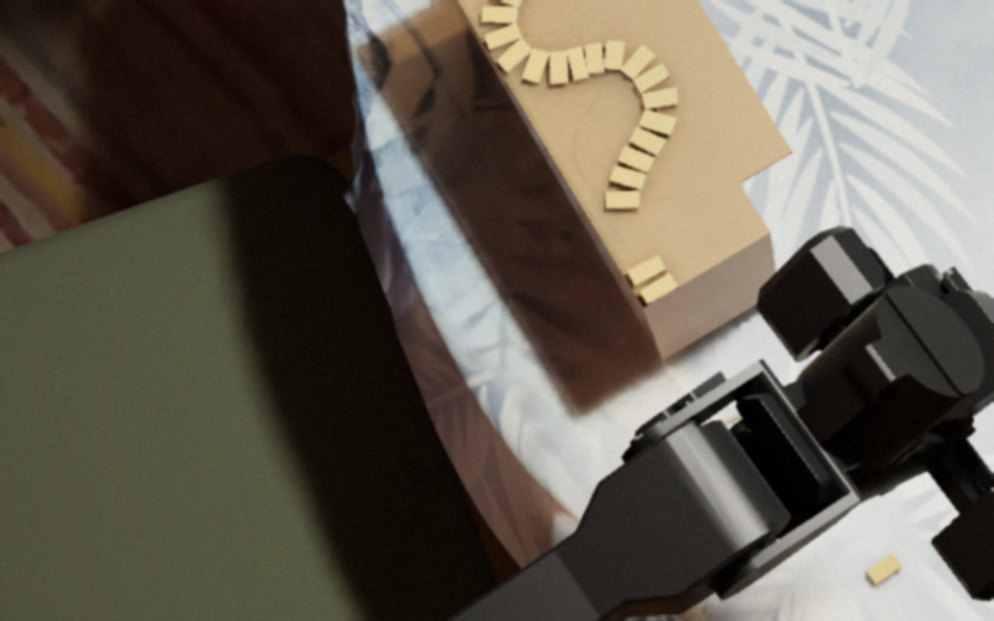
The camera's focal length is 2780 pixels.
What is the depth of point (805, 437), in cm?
119.9
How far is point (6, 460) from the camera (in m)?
1.972
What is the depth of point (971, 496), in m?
1.306
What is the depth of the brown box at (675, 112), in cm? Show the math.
Actual span ≈ 11.9 cm
Endpoints: (559, 180), (743, 73)
Apparent span = √((743 - 559)² + (180 - 73)²) = 213 px
Distance = focal length · actual span / apparent span = 2780 · 11.9 / 213 = 155.3 cm
